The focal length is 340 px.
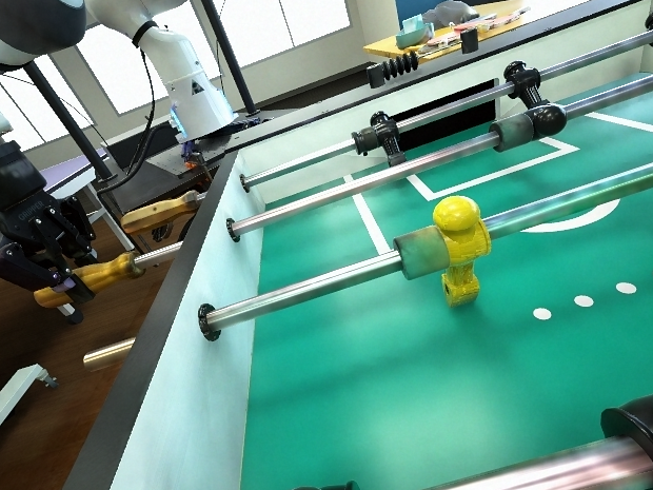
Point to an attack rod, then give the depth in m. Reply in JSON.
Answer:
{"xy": [455, 243], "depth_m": 0.230}

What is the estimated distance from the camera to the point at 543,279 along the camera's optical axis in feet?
0.948

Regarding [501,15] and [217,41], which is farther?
[501,15]

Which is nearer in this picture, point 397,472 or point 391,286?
point 397,472

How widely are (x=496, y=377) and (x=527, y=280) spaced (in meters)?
0.102

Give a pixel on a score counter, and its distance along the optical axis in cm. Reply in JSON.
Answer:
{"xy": [471, 46], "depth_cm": 56.4}

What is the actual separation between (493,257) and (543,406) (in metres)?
0.149

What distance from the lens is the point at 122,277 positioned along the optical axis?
15.13 inches

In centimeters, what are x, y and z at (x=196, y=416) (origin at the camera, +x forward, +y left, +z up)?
(20.6, 8.0, -10.5)

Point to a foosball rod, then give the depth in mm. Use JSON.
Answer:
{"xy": [384, 136], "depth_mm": 484}

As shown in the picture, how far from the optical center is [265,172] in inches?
19.83

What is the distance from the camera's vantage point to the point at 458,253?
0.760 ft

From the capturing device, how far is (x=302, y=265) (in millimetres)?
421

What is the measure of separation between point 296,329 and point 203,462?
0.148m

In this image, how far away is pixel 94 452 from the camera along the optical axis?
0.497 ft

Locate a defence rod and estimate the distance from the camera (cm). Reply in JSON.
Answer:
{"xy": [546, 126], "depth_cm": 33.4}

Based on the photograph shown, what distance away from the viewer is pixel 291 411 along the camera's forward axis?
10.29 inches

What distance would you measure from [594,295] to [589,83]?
0.508 meters

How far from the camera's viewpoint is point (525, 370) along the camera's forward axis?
0.232 metres

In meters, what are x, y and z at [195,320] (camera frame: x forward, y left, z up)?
(0.242, 0.095, -0.055)

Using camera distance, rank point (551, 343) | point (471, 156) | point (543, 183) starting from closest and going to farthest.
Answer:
point (551, 343) → point (543, 183) → point (471, 156)
